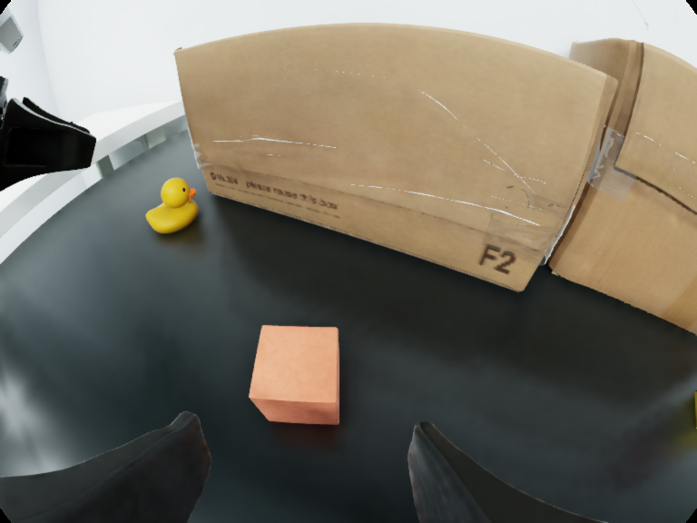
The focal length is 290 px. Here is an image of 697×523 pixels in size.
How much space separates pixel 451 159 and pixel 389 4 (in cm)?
27.0

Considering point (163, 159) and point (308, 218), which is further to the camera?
point (163, 159)

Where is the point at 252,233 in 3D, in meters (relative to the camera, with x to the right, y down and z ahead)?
(-0.078, -0.022, 0.229)

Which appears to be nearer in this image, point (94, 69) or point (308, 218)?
point (308, 218)

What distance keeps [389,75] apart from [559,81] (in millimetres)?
84

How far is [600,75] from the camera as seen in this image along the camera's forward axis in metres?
0.077

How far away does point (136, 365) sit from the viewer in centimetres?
14.0

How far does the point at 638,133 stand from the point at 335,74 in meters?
0.180

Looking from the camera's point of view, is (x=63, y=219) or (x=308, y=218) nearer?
(x=308, y=218)

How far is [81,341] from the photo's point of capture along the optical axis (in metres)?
0.145

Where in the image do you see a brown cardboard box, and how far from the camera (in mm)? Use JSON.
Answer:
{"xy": [339, 103], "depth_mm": 151}

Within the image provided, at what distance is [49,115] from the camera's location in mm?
121

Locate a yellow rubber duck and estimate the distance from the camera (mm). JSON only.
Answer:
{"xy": [177, 217], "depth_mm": 228}

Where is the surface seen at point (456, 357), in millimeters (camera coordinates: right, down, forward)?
(61, 54, 152)

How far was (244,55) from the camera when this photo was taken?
0.152 m

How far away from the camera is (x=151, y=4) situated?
34.0 centimetres

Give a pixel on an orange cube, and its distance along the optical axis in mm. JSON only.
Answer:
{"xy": [299, 367], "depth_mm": 112}

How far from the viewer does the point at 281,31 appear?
0.131m

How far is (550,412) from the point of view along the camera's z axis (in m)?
0.121

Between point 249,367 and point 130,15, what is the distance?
31.44 inches
